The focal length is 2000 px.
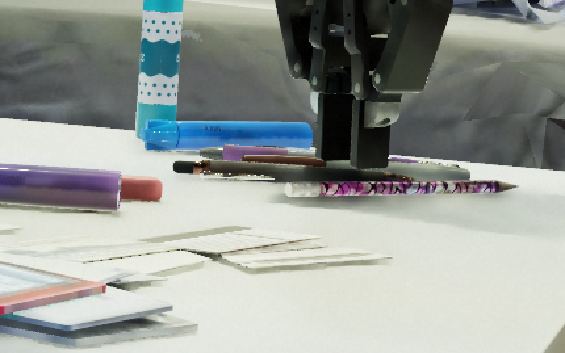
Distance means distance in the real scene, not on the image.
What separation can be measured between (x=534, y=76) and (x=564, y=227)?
152.7 cm

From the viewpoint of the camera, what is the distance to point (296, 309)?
2.477 ft

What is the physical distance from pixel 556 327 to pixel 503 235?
0.799 feet

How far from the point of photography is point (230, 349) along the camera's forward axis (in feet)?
2.203

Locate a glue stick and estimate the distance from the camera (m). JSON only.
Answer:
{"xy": [164, 62], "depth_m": 1.328}

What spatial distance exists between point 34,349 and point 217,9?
7.166 ft

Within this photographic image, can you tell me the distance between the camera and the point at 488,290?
827 mm

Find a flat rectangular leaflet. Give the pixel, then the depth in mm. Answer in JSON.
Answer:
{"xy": [7, 297], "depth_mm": 680}

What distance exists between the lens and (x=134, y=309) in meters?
0.684

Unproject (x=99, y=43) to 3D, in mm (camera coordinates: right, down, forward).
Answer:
(-245, -178, 2671)

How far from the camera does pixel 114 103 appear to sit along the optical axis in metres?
2.642

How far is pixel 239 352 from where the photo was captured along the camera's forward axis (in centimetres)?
66.8

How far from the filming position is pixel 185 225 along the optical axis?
0.956 meters

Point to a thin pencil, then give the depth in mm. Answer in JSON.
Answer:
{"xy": [443, 185], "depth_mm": 1145}

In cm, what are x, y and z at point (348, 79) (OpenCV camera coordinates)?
(3.7, -5.5, 112.1)

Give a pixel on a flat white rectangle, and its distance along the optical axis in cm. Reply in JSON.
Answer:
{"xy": [62, 318], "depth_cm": 66.6}

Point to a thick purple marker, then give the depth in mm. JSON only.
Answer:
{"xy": [51, 188], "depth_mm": 972}

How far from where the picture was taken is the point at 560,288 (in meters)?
0.847
